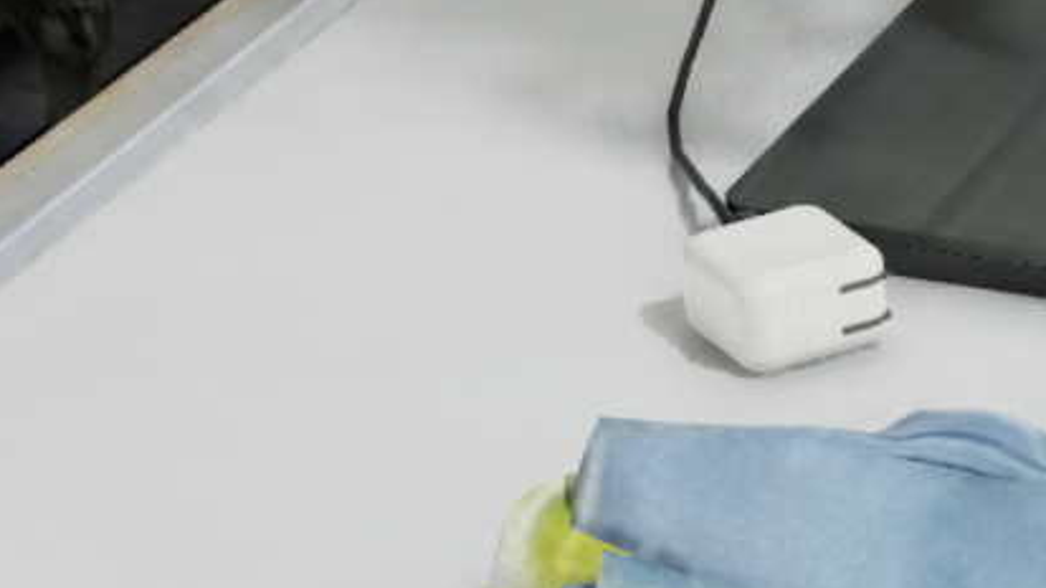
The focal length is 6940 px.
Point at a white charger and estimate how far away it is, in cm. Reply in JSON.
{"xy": [773, 262], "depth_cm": 190.6}
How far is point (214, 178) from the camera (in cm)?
203.8
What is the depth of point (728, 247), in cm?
191.8
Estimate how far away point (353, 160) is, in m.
2.044
